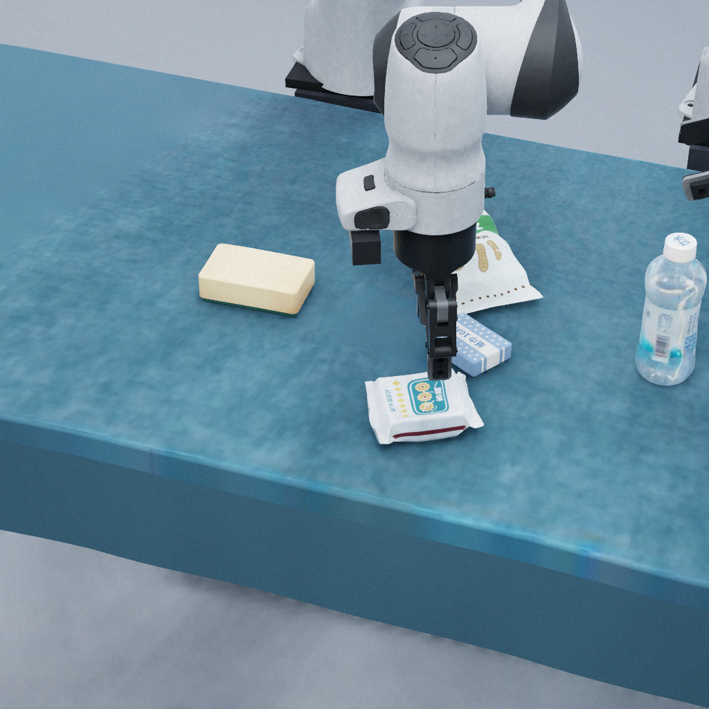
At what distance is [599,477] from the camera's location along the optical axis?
1.725m

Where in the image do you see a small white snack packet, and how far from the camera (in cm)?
[417,410], 176.2 cm

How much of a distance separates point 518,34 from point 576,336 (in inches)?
16.40

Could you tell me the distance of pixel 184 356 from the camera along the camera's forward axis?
1875 mm

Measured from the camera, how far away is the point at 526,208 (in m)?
2.096

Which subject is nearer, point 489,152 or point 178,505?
point 178,505

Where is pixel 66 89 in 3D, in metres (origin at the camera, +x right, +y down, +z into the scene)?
(-0.366, -0.336, 2.319)

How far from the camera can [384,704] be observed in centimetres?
246.2

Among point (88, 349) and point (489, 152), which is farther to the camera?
point (489, 152)

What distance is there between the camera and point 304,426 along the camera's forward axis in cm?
178.6

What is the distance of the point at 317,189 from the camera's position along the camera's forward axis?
2.130m

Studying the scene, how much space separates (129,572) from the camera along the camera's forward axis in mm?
2665

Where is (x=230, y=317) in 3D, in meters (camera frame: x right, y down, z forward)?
(-0.131, -0.039, 1.929)

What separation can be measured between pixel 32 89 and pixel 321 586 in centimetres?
85.7

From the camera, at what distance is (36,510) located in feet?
6.131

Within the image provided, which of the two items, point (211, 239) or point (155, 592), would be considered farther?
point (155, 592)

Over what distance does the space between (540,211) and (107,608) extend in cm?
92.8

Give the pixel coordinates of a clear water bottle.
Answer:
[668, 306]

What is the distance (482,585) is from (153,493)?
337mm
